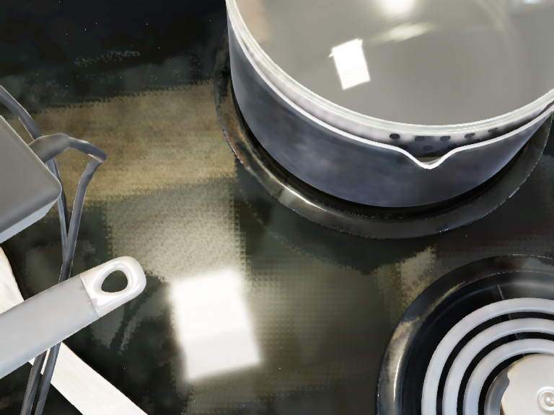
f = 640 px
farther object (the pan at [27, 338] | the dark grey pot at [313, 149])	the dark grey pot
straight-line distance the dark grey pot at [313, 149] to the pan at [27, 338]	6.7in
camera range to point [257, 64]	13.0in
further back: point [214, 43] or point [301, 360]	point [214, 43]
estimated depth of point [477, 300]	15.9in
nearest pick (point [192, 212], point [276, 73])	point [276, 73]
